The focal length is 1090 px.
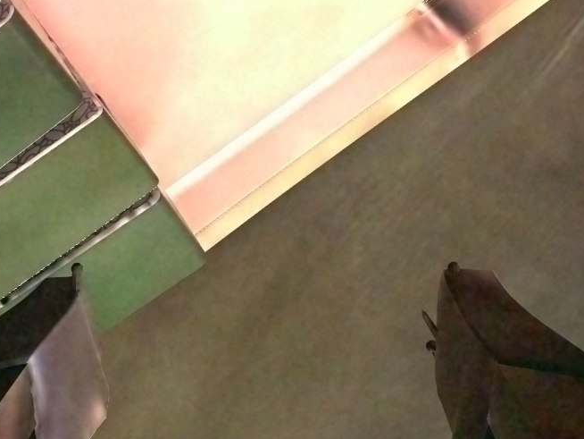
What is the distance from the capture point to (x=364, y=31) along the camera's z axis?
0.247m

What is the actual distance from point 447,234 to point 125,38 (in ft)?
0.419

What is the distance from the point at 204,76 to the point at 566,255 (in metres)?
0.162

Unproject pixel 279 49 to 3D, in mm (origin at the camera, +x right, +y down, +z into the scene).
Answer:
(-3, -37, 238)

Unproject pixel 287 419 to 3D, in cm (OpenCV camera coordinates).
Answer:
(-0.1, 6.0, 32.7)

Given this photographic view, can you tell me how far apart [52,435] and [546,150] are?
203mm

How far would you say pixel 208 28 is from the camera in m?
0.226

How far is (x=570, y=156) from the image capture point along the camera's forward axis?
0.317 metres

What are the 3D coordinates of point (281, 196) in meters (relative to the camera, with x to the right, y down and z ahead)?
(-0.003, -0.006, 0.269)

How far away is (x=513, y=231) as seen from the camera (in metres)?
0.325

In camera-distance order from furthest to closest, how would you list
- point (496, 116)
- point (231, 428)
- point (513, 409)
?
1. point (231, 428)
2. point (496, 116)
3. point (513, 409)

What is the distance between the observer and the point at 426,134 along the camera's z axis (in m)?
0.281

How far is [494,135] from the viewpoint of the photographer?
0.294 meters

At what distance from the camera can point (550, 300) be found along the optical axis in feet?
1.177

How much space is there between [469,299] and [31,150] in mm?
77

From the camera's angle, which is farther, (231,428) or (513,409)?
(231,428)

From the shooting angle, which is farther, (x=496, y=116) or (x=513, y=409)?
(x=496, y=116)

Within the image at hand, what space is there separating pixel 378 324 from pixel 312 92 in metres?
0.095

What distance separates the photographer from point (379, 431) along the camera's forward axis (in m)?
0.356

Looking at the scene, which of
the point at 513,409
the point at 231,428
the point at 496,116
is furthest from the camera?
the point at 231,428

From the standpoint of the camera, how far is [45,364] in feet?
0.458

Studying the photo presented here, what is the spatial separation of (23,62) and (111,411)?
0.460ft
